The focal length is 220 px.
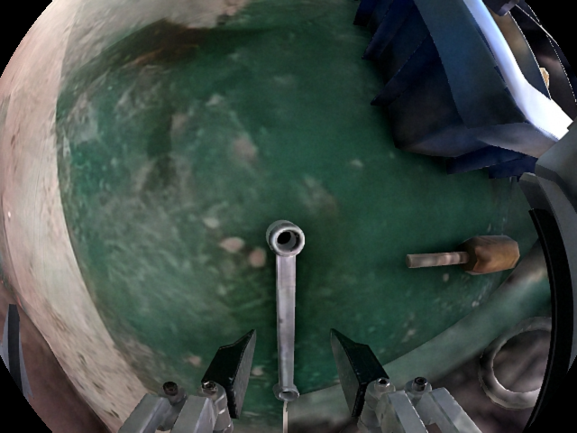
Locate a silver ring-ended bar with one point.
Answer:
(288, 285)

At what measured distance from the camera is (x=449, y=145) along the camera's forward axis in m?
0.097

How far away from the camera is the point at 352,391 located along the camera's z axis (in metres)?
0.063

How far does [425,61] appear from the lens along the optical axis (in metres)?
0.069

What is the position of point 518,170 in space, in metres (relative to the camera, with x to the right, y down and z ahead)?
(0.164, -0.033, 0.093)

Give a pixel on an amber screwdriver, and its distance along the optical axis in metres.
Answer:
(487, 252), 0.103 metres

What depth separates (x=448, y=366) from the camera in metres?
0.103

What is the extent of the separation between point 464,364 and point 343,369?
0.109m

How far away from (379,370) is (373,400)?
1.7cm

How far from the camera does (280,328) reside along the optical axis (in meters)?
0.124

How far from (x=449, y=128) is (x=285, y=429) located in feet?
0.679

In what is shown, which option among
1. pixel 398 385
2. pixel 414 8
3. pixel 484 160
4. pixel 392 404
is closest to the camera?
pixel 392 404

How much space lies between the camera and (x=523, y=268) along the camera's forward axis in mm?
125

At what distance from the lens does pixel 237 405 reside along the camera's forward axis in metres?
0.060

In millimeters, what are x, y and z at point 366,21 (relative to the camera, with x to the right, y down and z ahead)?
(60, -149, 114)

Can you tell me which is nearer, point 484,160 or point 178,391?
point 178,391

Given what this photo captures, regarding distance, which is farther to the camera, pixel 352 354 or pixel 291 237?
pixel 291 237

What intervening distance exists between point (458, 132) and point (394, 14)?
73 mm

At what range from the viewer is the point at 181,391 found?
0.050 m
